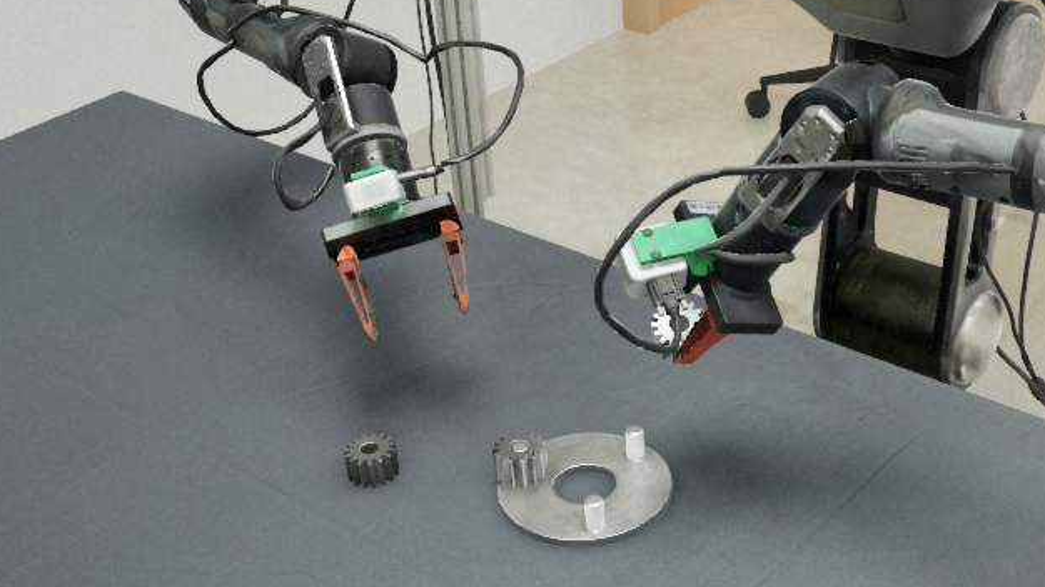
distance camera to the planetary gear at pixel (509, 472) - 120.0 centimetres.
grip width for the planetary gear at pixel (509, 472) - 4.2 centimetres.
the silver carrier plate z-depth - 119.6 centimetres.
the planetary gear at pixel (509, 472) to the silver carrier plate at pixel (641, 481) straight line - 10.4 centimetres.
